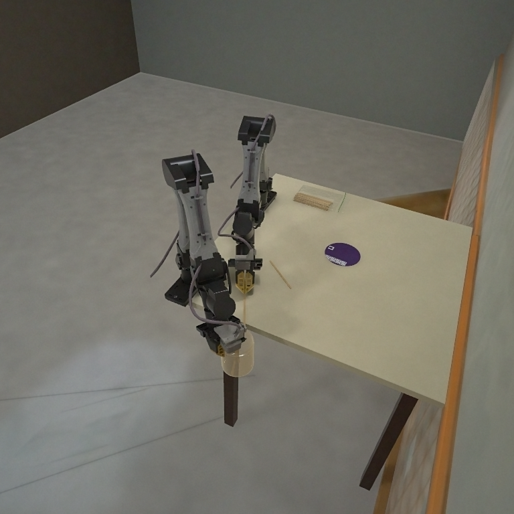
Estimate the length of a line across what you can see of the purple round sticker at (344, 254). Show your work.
Actual size: about 11.7 cm
Opposite edges: (325, 254), (359, 254)
Size in the image = 359 - 325 = 34 px
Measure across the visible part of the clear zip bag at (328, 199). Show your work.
Actual size: about 20.1 cm
Opposite edges: (296, 193), (347, 203)
Size in the image = sqrt((347 - 296)^2 + (203 - 193)^2) = 52 px
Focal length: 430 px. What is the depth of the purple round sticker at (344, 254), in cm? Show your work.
Depth = focal length * actual size / size in the image = 430 * 11.7 / 34 = 148.0 cm
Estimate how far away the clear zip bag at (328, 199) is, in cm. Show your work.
Depth = focal length * actual size / size in the image = 430 * 20.1 / 52 = 166.2 cm
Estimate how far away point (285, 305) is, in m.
1.261
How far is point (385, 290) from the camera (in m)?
1.326
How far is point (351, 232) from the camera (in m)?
1.539
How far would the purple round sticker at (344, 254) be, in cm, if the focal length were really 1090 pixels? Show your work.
Depth = focal length * actual size / size in the image = 1090 * 11.7 / 34 = 375.1 cm
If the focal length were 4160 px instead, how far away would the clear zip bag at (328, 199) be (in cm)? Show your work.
Depth = focal length * actual size / size in the image = 4160 * 20.1 / 52 = 1608.0 cm
